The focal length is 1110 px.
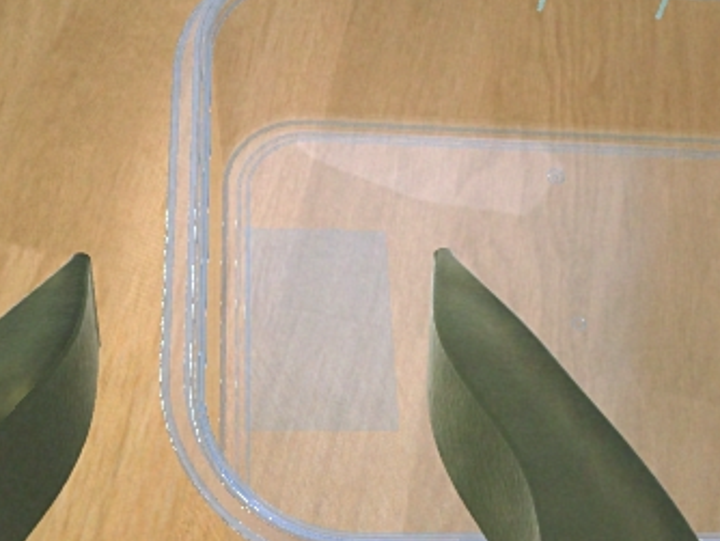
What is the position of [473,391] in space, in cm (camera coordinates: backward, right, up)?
(-14.6, 1.5, -1.6)

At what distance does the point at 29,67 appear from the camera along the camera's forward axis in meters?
0.392

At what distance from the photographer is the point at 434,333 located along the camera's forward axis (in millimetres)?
162

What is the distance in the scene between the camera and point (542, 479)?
0.130 meters

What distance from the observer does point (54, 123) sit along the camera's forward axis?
15.06 inches

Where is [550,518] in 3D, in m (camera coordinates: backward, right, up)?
(-0.124, 0.021, -0.027)

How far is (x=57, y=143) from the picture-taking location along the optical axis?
37.9 cm

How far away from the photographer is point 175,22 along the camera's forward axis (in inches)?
16.21

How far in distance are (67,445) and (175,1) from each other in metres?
0.293

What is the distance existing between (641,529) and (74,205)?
28.0 cm

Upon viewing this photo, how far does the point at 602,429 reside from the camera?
0.138m

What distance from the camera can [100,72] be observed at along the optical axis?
0.396 m

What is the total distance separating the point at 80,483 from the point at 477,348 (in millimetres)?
204

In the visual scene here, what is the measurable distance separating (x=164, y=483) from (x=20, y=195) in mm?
111

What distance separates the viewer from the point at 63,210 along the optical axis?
14.45 inches

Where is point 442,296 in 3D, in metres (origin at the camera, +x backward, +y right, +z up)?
(-0.167, 0.012, -0.004)

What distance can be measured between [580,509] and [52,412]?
7.0 cm
